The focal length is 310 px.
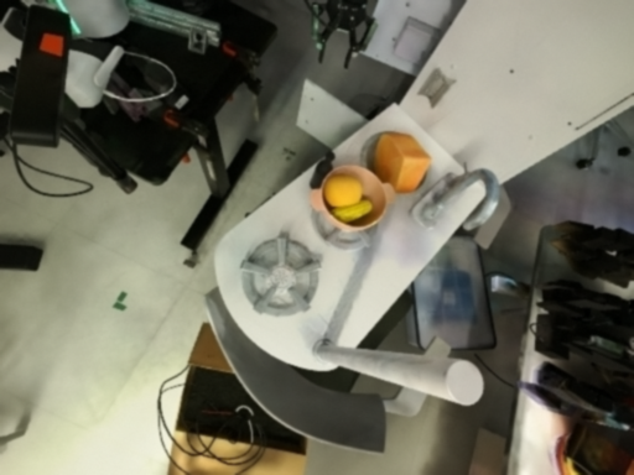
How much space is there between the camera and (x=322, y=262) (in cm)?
56.4

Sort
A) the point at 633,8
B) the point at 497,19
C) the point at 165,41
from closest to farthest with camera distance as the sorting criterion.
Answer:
the point at 633,8, the point at 497,19, the point at 165,41

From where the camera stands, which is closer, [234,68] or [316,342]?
[316,342]

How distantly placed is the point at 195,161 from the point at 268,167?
1.176 feet

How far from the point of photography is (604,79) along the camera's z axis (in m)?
0.44

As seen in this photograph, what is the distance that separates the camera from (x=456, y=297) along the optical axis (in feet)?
4.64

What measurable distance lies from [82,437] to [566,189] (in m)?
2.76

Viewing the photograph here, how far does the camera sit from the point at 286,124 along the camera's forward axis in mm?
1683

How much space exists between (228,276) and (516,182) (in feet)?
6.44

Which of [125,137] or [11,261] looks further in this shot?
[11,261]

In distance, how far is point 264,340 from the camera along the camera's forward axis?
0.50 meters

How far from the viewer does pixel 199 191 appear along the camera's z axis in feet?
4.85

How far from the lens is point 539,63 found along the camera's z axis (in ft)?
1.57

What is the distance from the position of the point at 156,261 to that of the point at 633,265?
175.2cm

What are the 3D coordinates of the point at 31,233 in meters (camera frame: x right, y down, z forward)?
(-1.200, -0.018, 1.287)

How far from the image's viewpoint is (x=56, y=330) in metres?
1.20

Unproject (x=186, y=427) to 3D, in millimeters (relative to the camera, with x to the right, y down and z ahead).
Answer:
(-415, 603, 972)
